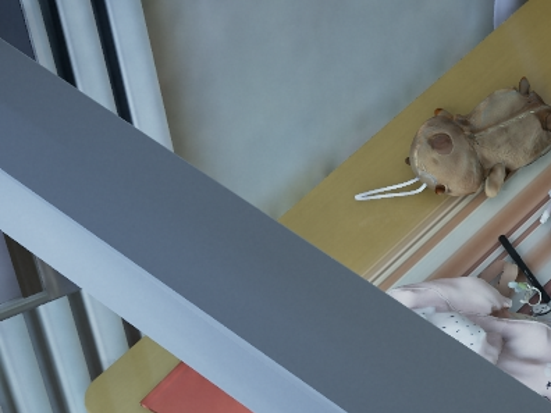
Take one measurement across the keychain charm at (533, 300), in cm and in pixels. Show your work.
True span ~ 7.7 cm
Edge pixels: (509, 283), (549, 312)
Span in pixels = sqrt((549 - 509)**2 + (312 - 283)**2) = 49 px
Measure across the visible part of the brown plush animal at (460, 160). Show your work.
True span ~ 16.0 cm
Edge pixels: (427, 120), (491, 197)
Span in pixels = sqrt((491 - 427)**2 + (197 - 120)**2) = 100 px
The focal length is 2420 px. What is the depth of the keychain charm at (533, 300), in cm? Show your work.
Depth = focal length * true span / span in pixels = 2420 * 7.7 / 49 = 380.3 cm
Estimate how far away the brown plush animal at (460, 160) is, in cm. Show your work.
Depth = focal length * true span / span in pixels = 2420 * 16.0 / 100 = 387.2 cm
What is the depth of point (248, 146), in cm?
378.4
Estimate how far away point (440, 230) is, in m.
3.739
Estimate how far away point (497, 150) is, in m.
3.772
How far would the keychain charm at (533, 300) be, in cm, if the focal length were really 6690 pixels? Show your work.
Depth = focal length * true span / span in pixels = 6690 * 7.7 / 49 = 1051.3 cm
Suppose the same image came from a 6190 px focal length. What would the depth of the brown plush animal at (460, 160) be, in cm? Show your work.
Depth = focal length * true span / span in pixels = 6190 * 16.0 / 100 = 990.4 cm
